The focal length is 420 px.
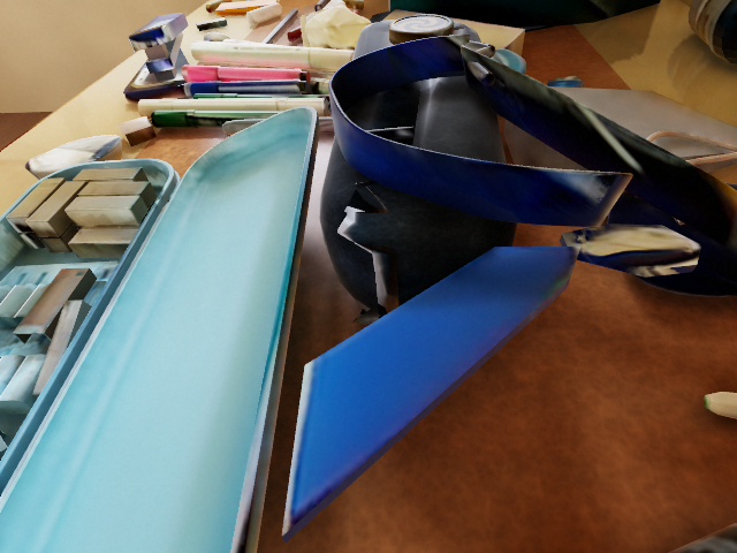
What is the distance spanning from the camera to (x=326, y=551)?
0.113m

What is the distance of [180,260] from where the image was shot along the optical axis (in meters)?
0.173

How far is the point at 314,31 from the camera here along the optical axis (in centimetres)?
34.2

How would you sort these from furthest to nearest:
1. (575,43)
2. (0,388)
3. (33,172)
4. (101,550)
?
(575,43) → (33,172) → (0,388) → (101,550)

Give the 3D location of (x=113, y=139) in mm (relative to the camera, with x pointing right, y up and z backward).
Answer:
(-164, 88, -272)

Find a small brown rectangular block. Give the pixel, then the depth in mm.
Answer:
(51, 301), 161 mm

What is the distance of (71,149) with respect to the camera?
260mm

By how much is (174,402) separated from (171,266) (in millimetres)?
70

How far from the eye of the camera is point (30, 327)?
153 millimetres

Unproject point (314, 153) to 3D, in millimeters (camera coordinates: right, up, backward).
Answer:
(-22, 50, -174)

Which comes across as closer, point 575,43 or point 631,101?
point 631,101

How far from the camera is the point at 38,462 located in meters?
0.111

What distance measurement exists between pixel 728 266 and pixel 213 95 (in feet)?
1.047

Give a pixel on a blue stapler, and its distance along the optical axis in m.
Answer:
(153,33), 0.324 m

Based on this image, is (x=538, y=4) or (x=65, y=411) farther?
(x=538, y=4)

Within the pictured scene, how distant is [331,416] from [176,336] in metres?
0.077

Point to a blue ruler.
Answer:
(464, 328)

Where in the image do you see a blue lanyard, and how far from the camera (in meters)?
(522, 191), 0.109 meters

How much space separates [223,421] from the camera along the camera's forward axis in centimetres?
10.7

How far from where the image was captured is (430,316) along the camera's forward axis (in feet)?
0.340

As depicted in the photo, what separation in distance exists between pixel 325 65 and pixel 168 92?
0.128 m
